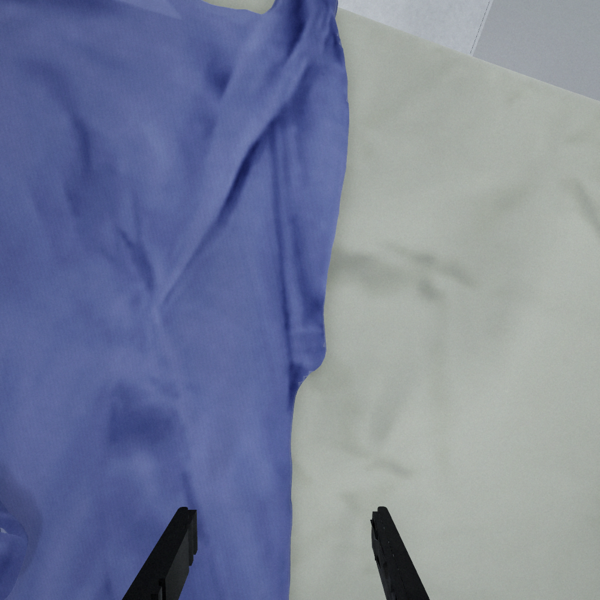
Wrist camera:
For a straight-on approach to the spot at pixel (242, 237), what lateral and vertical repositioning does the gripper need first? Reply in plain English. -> Depth aside, aligning with the spot at pixel (242, 237) needs a move of 18 millimeters to the left and 114 millimeters up.
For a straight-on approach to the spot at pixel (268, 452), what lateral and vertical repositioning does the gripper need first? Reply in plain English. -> Depth aside, aligning with the spot at pixel (268, 452) needs a move of 8 millimeters to the left and 16 millimeters up.
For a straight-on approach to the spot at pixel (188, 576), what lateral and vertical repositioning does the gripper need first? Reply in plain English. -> Depth aside, aligning with the spot at pixel (188, 576) needs a move of 46 millimeters to the left and 45 millimeters down.
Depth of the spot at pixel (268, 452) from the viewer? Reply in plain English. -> Along the camera's viewing axis, the spot at pixel (268, 452) is 125 millimeters out.
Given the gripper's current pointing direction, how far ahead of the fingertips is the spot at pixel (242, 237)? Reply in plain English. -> The forward offset of the spot at pixel (242, 237) from the gripper's fingertips along the gripper's axis is 20 millimeters.
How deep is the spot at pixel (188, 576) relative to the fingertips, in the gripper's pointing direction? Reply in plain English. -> Depth-wise, along the approach, the spot at pixel (188, 576) lies in front of the fingers by 22 millimeters.
